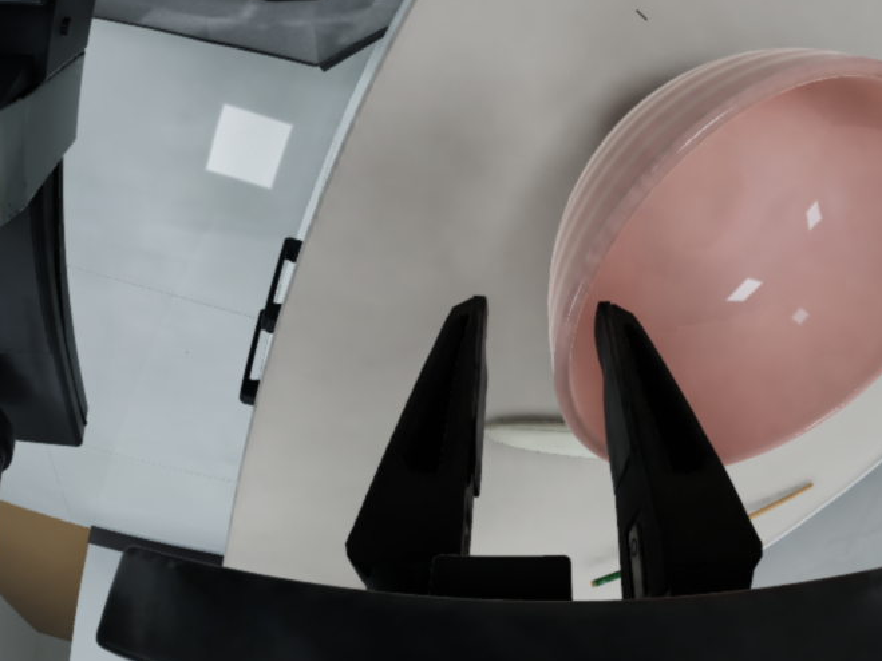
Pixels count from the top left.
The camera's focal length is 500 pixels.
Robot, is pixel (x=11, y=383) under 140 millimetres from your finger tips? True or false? False.
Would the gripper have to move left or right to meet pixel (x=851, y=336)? Right.
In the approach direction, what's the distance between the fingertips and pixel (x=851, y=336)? 3 centimetres.
